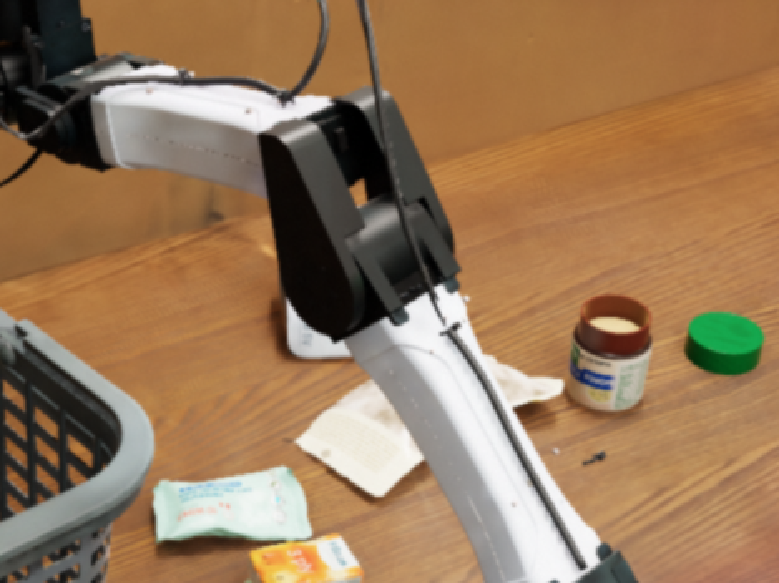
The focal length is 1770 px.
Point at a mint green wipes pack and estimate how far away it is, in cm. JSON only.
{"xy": [244, 497], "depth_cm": 137.3}
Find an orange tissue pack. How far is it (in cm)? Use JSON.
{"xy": [298, 567], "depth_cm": 126.7}
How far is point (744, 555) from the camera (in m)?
1.373
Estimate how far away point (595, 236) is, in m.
1.736
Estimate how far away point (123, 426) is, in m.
1.015
